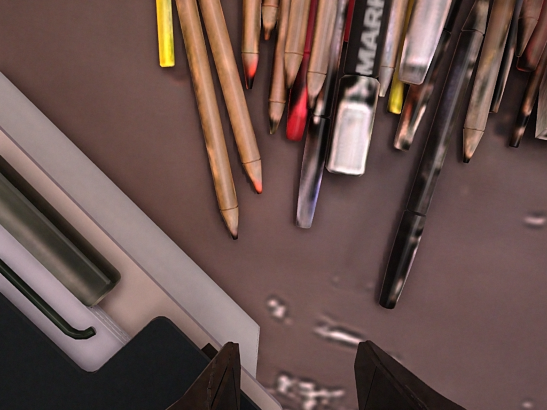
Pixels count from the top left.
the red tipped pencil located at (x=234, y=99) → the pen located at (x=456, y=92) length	0.096 metres.
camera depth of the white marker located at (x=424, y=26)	0.201 metres.
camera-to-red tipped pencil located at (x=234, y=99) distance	0.216 metres.
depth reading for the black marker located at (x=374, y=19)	0.199 metres.
